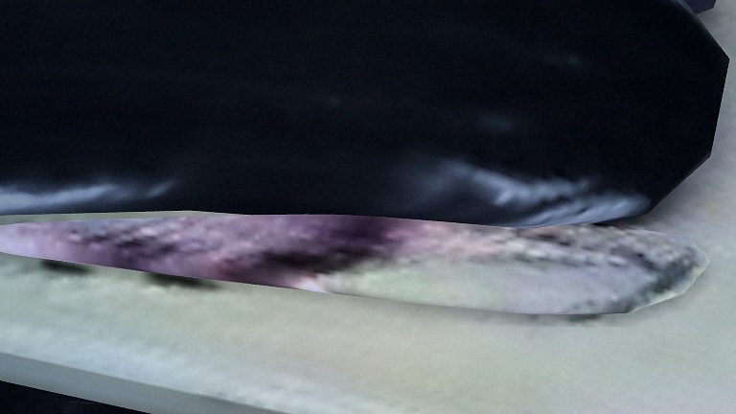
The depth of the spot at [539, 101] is 1.41 m.
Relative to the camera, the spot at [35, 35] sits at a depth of 1.42 m.
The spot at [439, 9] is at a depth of 1.43 m.
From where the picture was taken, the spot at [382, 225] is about 1.46 m away.
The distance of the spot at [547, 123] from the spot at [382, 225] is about 0.11 m.
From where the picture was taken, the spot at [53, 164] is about 1.43 m away.
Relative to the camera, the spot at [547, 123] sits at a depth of 1.41 m.
